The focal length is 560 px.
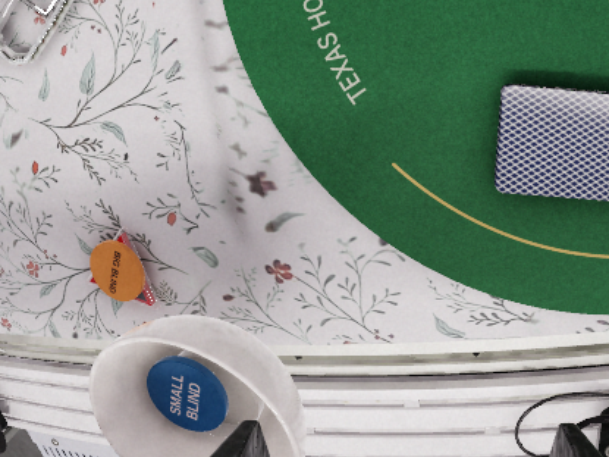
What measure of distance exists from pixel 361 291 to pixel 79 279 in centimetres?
23.9

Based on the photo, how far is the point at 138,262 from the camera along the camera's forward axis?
403 mm

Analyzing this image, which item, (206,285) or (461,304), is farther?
(206,285)

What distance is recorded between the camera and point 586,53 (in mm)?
271

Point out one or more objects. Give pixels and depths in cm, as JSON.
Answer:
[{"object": "orange big blind button", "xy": [113, 260], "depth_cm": 40.6}, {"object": "blue small blind button", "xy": [172, 382], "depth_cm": 29.5}]

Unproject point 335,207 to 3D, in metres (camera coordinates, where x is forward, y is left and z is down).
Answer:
(0.353, -0.019, -0.013)

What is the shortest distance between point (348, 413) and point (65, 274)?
10.24 inches

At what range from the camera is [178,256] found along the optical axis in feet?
1.325

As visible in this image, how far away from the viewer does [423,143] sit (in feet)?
1.045

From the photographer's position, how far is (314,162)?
1.126ft

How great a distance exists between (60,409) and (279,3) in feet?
1.509

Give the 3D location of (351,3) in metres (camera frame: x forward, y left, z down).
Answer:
(0.300, -0.024, -0.128)

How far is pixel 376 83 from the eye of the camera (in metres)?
0.314

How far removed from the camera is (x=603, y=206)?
299 millimetres

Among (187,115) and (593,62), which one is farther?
(187,115)

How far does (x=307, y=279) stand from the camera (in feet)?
1.244

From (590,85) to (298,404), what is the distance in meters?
0.233

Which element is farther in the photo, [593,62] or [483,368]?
[483,368]
